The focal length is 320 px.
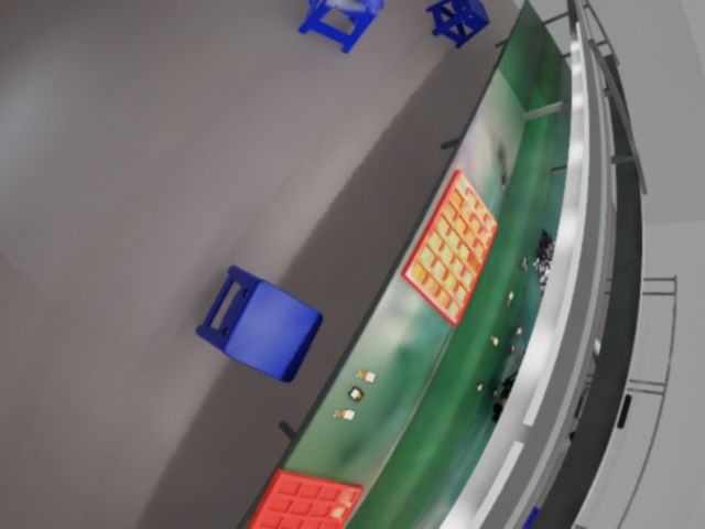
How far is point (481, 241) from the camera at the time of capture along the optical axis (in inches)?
49.79

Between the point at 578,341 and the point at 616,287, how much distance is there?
1.20 metres

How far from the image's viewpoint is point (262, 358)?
3.447 feet

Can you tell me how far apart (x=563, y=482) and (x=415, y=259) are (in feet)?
3.84

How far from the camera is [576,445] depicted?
0.97 meters

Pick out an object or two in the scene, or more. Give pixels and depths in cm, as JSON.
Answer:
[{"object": "red tray", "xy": [452, 263], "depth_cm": 115.2}]

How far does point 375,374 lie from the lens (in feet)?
3.22

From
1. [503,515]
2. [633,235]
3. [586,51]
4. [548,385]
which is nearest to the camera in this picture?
[503,515]

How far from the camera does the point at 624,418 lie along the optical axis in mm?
1016

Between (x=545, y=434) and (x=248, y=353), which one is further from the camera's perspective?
(x=248, y=353)

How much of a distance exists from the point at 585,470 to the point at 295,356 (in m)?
1.31

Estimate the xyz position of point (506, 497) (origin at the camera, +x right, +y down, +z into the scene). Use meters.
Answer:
(0.270, 0.410, 0.405)

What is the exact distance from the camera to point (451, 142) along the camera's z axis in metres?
2.17

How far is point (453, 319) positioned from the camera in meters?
1.15

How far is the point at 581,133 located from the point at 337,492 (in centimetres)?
159.4

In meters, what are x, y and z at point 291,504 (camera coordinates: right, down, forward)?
(-0.190, 0.743, 0.774)

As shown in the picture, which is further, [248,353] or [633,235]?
[633,235]

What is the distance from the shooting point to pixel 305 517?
0.79m
